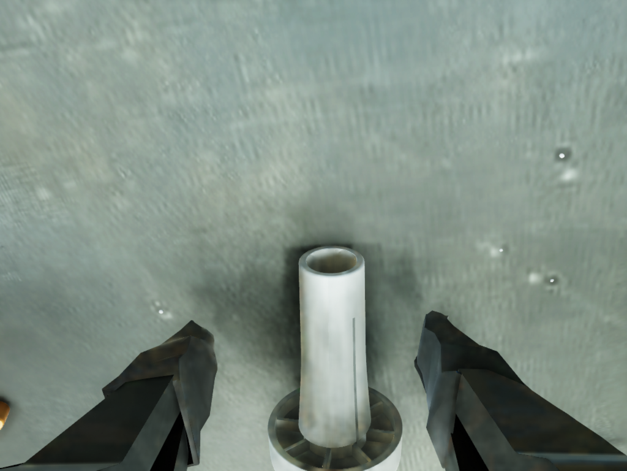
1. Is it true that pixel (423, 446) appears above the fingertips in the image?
nope
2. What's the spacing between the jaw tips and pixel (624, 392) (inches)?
approx. 3.6 in
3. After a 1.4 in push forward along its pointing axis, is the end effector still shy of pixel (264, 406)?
nope
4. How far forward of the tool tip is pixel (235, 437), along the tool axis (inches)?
approx. 0.7 in
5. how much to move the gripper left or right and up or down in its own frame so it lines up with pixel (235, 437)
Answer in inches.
left: 0.9 in / down: 1.8 in
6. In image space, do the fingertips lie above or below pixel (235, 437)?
above
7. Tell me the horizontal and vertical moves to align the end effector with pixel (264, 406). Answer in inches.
left: 0.5 in / down: 1.3 in
